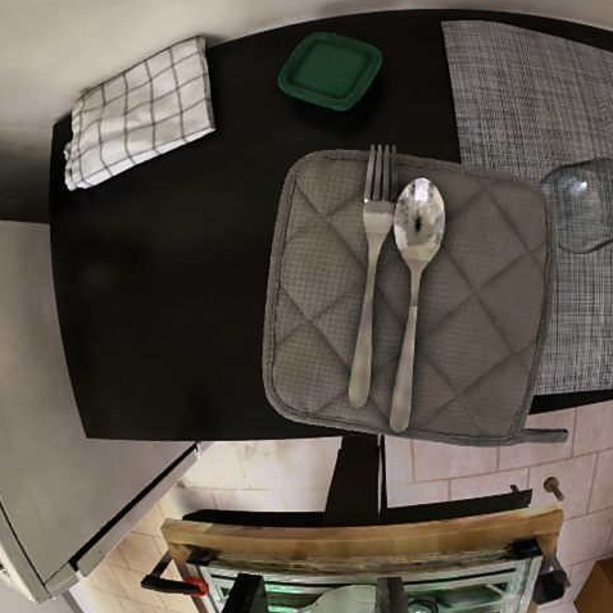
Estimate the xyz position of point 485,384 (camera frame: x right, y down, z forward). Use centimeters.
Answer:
(12.7, 5.4, 23.0)

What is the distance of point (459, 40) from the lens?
31.4 centimetres

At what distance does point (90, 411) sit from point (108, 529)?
0.339 meters

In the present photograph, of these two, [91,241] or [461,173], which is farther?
[91,241]

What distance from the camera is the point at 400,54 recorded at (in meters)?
0.335

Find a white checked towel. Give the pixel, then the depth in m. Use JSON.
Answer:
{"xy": [116, 131], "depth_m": 0.386}

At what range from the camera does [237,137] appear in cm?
37.9

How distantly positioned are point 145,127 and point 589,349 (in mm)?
588

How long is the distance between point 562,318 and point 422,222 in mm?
224

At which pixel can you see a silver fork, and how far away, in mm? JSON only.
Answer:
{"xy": [376, 212], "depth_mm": 242}

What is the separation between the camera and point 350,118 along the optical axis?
0.353m

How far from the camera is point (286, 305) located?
0.258 metres

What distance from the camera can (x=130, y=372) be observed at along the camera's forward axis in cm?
43.2

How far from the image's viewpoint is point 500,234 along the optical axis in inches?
8.84

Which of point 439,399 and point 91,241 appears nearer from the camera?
point 439,399

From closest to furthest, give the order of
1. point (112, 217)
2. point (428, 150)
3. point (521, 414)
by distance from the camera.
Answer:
1. point (521, 414)
2. point (428, 150)
3. point (112, 217)

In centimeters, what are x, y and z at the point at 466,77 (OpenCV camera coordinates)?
(16.6, -26.0, 31.9)

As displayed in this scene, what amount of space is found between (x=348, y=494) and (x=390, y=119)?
21.56 inches

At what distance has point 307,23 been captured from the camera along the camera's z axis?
35.2 cm

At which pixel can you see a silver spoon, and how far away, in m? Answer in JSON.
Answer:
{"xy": [423, 213], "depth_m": 0.231}
